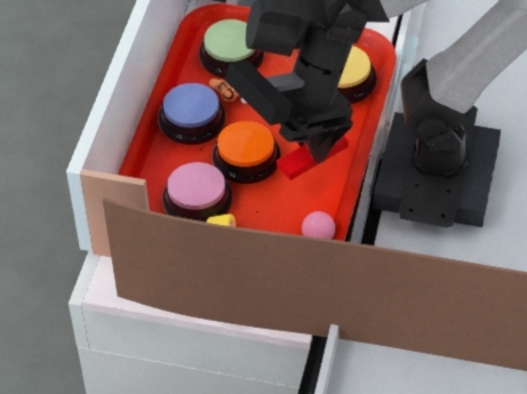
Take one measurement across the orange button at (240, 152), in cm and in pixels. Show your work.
True size ~ 8.6 cm
Edge pixels: (212, 152), (280, 152)
Size in pixels = 280 - 212 = 68 px
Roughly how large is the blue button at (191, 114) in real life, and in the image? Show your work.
True size ~ 8.8 cm
Edge pixels: (157, 114), (226, 114)
Size in pixels = 226 - 157 = 69 px
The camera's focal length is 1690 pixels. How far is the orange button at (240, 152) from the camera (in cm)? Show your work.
Depth = focal length * true size / size in pixels = 1690 * 8.6 / 68 = 213.7 cm
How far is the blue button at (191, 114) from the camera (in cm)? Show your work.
Depth = focal length * true size / size in pixels = 1690 * 8.8 / 69 = 215.5 cm
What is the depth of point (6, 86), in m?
3.279
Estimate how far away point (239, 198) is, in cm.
210.9
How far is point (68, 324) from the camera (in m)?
2.931
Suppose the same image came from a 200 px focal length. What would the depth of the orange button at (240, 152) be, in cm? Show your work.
Depth = focal length * true size / size in pixels = 200 * 8.6 / 68 = 25.3 cm
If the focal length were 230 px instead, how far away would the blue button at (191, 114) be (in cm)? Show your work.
Depth = focal length * true size / size in pixels = 230 * 8.8 / 69 = 29.3 cm
